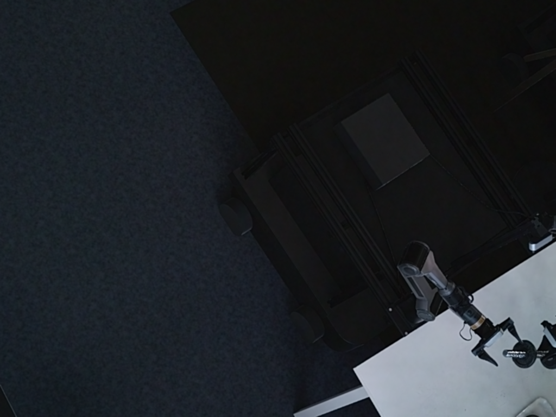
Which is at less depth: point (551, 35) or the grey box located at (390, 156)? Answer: Should be the grey box located at (390, 156).
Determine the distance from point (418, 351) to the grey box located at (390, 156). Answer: Roughly 0.67 m in a straight line.
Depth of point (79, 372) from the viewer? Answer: Close to 4.64 m.
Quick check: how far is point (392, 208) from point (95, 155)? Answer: Around 1.18 m.
